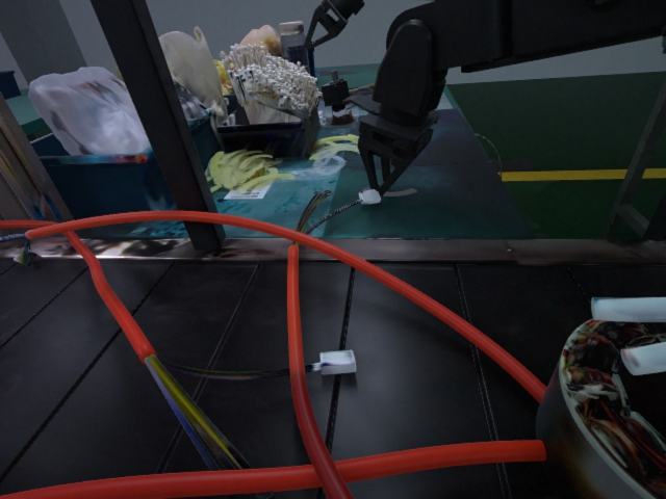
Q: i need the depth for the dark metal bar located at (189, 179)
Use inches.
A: 14.4 inches
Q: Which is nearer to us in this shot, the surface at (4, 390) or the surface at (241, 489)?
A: the surface at (241, 489)
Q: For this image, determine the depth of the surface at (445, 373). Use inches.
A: 10.2 inches
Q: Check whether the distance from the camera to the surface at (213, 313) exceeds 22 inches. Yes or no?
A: no
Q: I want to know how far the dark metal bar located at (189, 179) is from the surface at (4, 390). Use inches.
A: 9.0 inches
